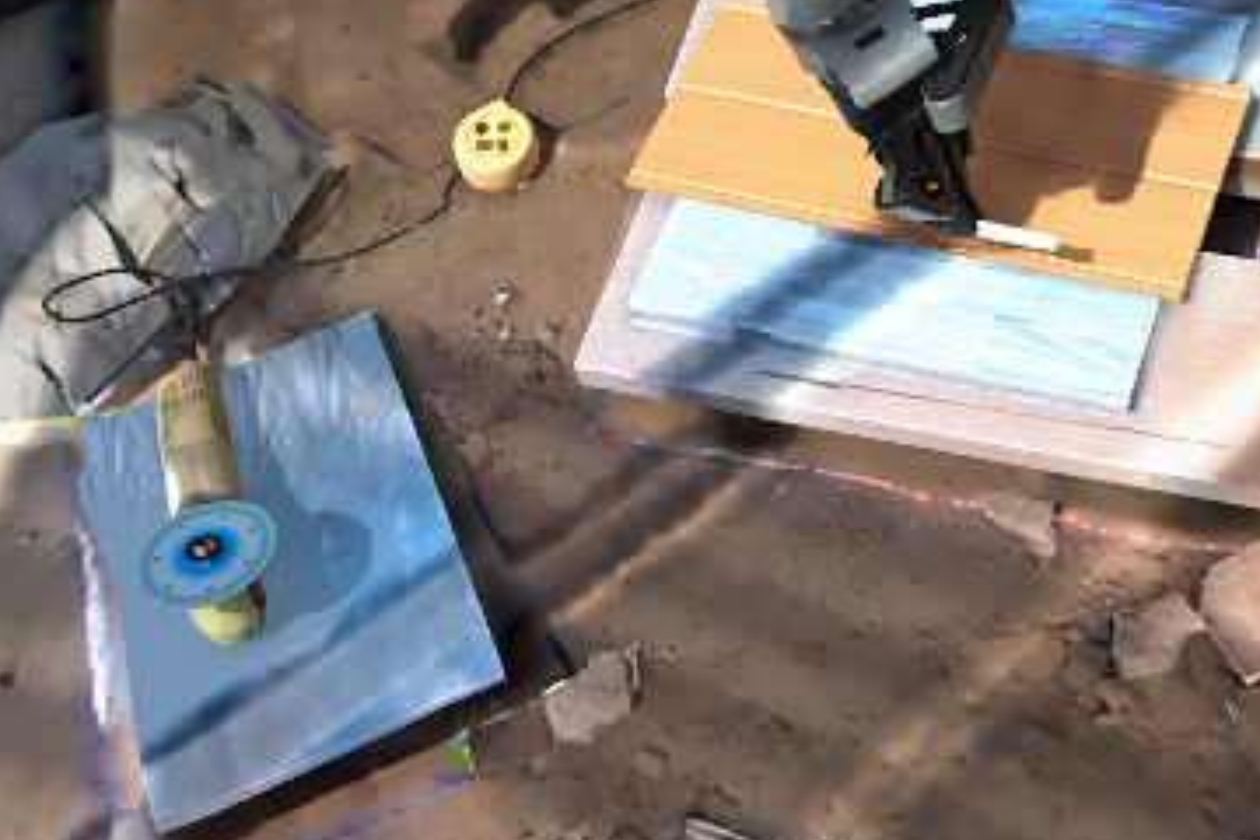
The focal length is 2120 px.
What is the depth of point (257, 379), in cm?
173.5
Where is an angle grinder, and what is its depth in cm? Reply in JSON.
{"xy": [229, 593], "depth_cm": 148.6}
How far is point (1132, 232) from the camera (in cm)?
161.3
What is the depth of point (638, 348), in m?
1.644
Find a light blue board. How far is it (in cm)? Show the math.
Position in the image: (848, 295)
Edge pixels: (651, 252), (1143, 355)
Size in the image = √((1143 − 651)² + (355 − 252)²) = 503 px
Real size ≈ 39.6 cm
Depth = focal length × real size ÷ size in the image = 2120 × 39.6 ÷ 503 = 166.9 cm
